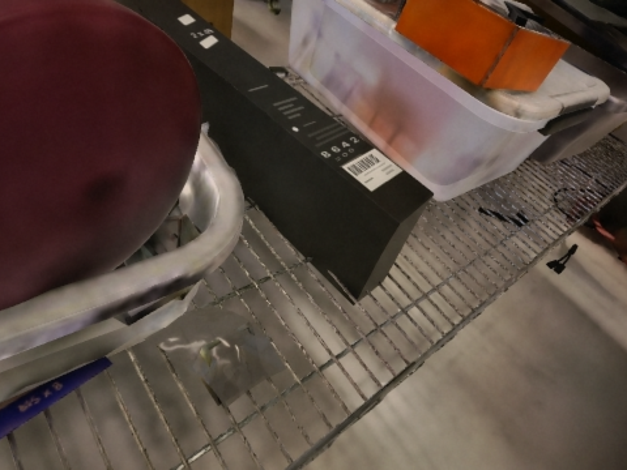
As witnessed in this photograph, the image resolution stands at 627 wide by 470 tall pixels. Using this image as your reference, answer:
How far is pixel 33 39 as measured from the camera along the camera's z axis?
0.387 ft

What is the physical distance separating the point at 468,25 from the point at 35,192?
38.4 centimetres

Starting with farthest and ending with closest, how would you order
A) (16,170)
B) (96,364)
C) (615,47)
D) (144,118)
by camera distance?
(615,47)
(96,364)
(144,118)
(16,170)

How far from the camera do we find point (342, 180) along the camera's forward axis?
333mm

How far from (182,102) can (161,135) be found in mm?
19

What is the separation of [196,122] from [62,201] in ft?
0.265

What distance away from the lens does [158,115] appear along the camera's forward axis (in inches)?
6.57

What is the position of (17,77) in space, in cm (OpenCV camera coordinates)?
(-8.8, -4.7, 11.7)

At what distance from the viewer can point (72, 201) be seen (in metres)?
0.150

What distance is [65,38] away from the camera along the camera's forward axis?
125mm

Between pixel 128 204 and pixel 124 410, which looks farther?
pixel 124 410

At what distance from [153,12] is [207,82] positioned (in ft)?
0.349

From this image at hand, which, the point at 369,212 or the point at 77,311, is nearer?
the point at 77,311

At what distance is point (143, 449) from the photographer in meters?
0.263

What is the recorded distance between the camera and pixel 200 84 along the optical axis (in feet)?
1.329

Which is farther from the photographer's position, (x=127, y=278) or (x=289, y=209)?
(x=289, y=209)

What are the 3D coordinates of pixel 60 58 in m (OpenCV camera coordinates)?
(-0.080, -0.056, 0.124)

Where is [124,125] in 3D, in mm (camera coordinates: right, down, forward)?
(-74, -43, 153)

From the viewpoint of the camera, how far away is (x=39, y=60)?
0.120 m

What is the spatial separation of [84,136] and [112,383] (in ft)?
0.709

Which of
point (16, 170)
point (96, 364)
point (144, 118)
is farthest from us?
point (96, 364)

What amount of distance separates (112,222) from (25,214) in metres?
0.040

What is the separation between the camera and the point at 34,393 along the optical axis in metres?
0.255
